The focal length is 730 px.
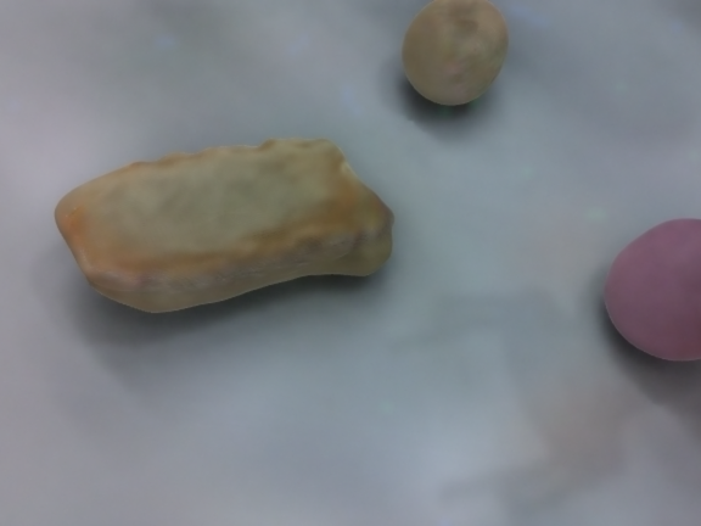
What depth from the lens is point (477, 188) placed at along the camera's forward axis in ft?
1.306

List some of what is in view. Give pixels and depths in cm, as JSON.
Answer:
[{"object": "beige round fruit", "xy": [466, 49], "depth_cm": 38.5}, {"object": "pink peach", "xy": [676, 268], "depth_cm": 33.2}]

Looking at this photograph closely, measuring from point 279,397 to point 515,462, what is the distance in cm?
10.8

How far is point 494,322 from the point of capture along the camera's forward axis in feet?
1.179

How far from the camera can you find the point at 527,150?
41.8 cm

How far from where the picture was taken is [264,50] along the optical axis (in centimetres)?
41.7

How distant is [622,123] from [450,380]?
20.6 cm

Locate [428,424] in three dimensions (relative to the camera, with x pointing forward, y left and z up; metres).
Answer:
(0.327, -0.035, -0.071)

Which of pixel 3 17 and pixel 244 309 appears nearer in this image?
pixel 244 309

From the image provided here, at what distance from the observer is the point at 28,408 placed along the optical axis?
29.5cm

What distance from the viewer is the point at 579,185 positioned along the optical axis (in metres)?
0.413

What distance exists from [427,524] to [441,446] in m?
0.034

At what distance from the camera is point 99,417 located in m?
0.299

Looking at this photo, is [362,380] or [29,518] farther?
[362,380]

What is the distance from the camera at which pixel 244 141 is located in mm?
383

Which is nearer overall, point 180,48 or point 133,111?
point 133,111

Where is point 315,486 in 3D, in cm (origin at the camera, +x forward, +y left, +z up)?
(30.4, 1.4, -9.3)

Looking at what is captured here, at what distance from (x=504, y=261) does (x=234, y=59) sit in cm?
18.6
